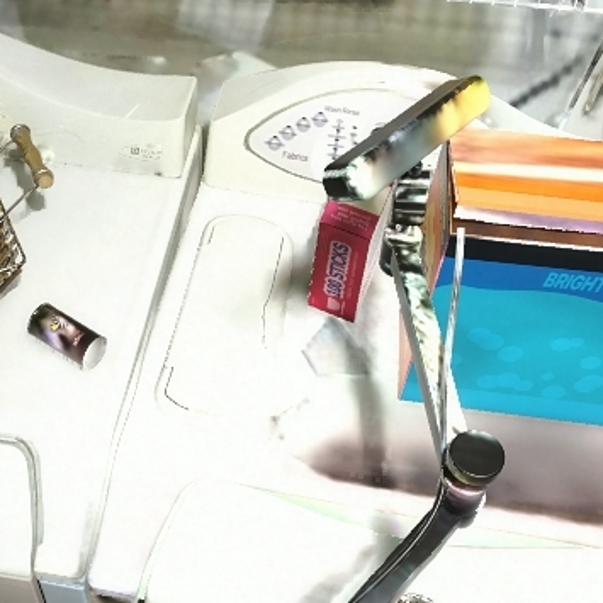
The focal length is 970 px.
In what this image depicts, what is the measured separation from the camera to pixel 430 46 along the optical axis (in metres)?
1.579

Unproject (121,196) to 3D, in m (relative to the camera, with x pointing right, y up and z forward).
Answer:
(-0.244, 0.143, 1.311)

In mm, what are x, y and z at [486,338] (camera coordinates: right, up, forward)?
(191, -39, 1021)

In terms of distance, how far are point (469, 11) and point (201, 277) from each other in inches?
25.66

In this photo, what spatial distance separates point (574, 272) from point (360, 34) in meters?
0.767

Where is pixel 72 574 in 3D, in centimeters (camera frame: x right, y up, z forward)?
(-24.8, -29.5, 103.5)

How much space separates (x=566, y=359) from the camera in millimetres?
1033

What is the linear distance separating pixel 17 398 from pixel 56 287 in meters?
0.169

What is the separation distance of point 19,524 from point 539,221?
2.062 feet

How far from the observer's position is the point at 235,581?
1028 millimetres

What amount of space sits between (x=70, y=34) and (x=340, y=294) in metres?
0.756

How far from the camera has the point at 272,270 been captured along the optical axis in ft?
4.018

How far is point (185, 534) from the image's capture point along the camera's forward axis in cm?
103.8

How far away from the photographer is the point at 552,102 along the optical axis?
1.646 metres

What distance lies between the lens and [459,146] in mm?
972

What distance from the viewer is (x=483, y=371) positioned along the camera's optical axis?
3.484 ft

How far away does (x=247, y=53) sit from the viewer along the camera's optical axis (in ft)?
5.284
